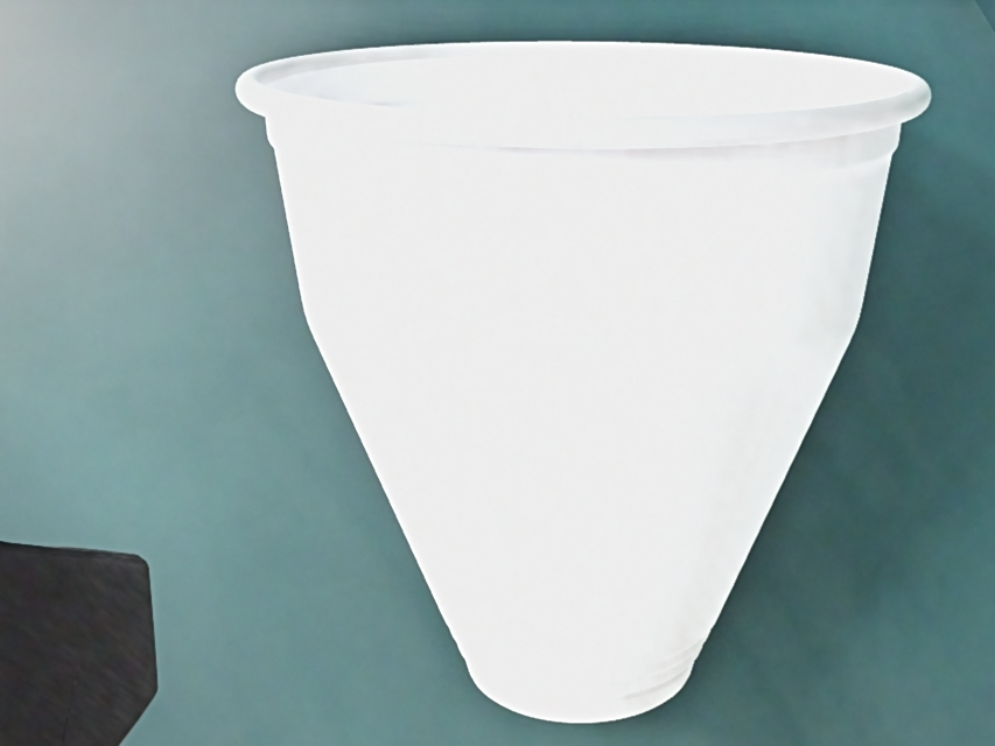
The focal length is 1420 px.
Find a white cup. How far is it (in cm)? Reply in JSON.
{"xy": [548, 342], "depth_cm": 14.2}
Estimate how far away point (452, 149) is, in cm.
13.5
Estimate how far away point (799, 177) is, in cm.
14.1
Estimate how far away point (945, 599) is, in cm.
20.9
